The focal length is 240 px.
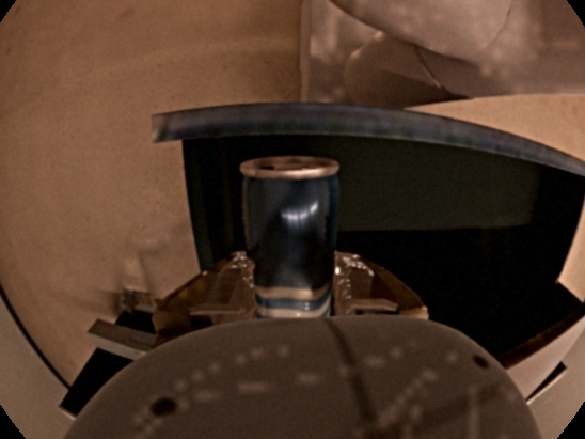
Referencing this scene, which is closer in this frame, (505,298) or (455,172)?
(455,172)

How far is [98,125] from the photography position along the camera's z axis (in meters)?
0.771

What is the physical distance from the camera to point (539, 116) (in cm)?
72.9

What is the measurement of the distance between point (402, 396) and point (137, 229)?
1190 mm

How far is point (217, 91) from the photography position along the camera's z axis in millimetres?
756

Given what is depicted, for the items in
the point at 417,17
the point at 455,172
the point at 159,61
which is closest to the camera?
the point at 417,17

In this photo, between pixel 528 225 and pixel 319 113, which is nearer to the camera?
pixel 319 113

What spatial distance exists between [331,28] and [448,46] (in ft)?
1.781

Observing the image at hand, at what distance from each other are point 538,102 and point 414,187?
1.425 m

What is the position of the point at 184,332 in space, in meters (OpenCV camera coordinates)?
(-0.034, 0.036, 0.065)

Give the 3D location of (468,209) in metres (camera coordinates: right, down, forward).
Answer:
(0.242, -0.012, 0.270)

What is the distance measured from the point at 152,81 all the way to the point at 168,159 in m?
0.334

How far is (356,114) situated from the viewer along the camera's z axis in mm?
127

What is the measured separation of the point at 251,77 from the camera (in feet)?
2.431

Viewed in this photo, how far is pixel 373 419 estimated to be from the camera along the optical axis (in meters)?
0.017

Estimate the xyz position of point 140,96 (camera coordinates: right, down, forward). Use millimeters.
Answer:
(-615, -492, 743)

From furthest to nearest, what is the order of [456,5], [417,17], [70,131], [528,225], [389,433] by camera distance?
1. [70,131]
2. [528,225]
3. [417,17]
4. [456,5]
5. [389,433]

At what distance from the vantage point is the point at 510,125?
76.8 cm

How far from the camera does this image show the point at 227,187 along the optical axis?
0.245 metres

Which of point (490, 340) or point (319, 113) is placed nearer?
point (319, 113)

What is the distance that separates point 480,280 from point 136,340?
1218mm

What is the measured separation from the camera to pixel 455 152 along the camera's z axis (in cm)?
24.2

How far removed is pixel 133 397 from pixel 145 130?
40.78 inches
